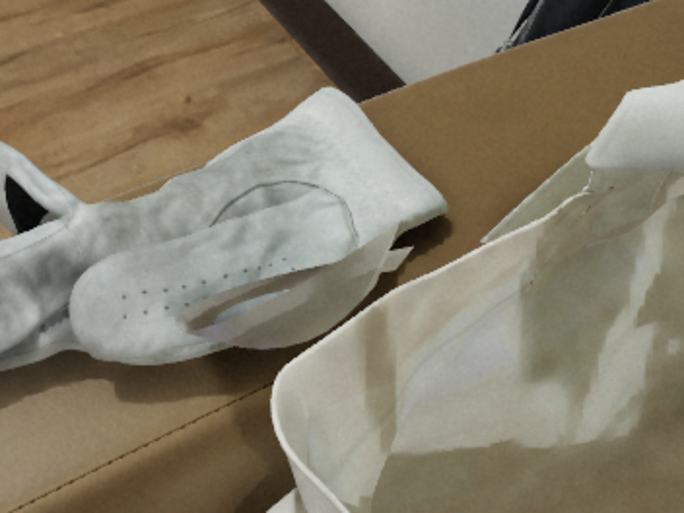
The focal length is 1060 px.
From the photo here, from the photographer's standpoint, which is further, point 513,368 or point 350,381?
point 513,368

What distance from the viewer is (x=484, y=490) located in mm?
421

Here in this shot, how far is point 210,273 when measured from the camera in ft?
1.060

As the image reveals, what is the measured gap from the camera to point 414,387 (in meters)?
0.283

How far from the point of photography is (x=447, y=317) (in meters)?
0.270

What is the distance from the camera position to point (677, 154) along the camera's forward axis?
0.263 meters

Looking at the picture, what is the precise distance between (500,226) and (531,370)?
0.220 feet

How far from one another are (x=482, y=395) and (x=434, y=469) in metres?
0.054

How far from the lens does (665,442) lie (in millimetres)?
462

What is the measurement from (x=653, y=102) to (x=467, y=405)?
12.9 centimetres

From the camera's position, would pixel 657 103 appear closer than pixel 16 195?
Yes

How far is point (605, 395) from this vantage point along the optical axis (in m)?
0.403

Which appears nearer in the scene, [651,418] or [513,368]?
[513,368]

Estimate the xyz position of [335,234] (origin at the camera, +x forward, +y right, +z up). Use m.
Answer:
(0.351, -0.002, 0.007)

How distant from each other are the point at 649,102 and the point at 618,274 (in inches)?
3.63

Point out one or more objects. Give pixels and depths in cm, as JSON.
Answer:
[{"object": "white glove", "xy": [341, 173], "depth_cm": 37.3}]

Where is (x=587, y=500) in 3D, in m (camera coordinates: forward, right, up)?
(0.509, 0.116, -0.115)

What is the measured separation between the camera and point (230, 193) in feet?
1.119
